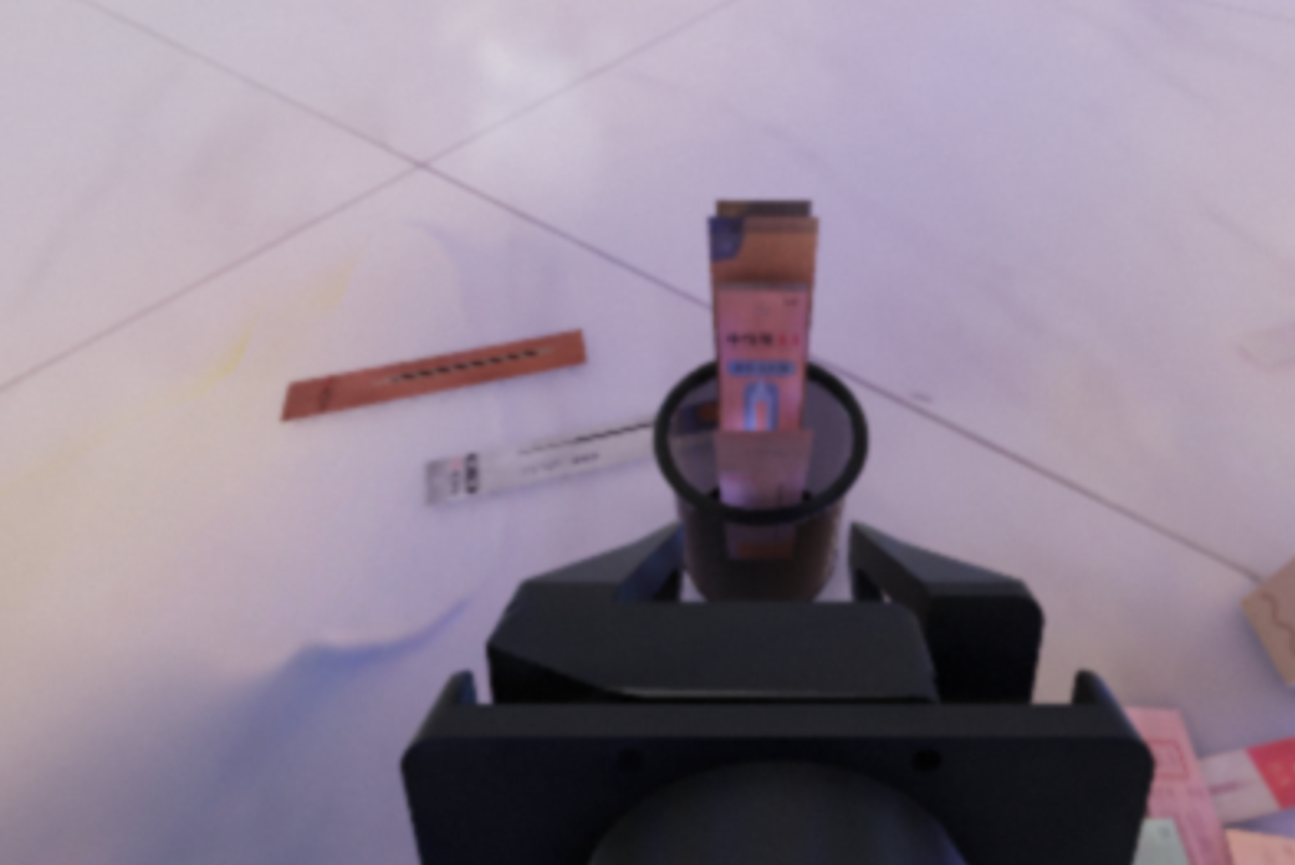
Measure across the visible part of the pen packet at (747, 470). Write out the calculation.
True span ≈ 3.2 cm
Opposite edges: (716, 470), (805, 470)
Span in pixels = 805 - 716 = 89 px
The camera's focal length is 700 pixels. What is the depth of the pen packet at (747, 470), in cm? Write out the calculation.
Distance from the camera = focal length × true span / span in pixels = 700 × 3.2 / 89 = 25.2 cm
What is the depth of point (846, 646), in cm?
10.9
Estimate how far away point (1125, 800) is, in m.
0.097
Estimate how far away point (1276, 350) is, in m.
0.470
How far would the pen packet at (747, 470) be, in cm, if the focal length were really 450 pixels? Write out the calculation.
Distance from the camera = focal length × true span / span in pixels = 450 × 3.2 / 89 = 16.2 cm
